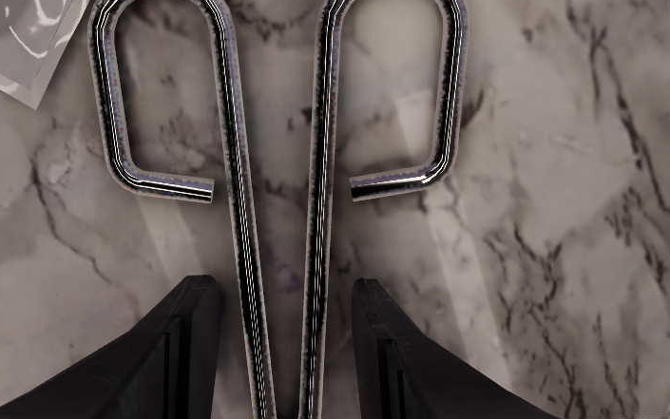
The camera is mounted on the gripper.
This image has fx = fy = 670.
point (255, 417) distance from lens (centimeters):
15.5
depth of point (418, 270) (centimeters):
15.6
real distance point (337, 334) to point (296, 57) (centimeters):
6.5
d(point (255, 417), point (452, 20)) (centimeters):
9.8
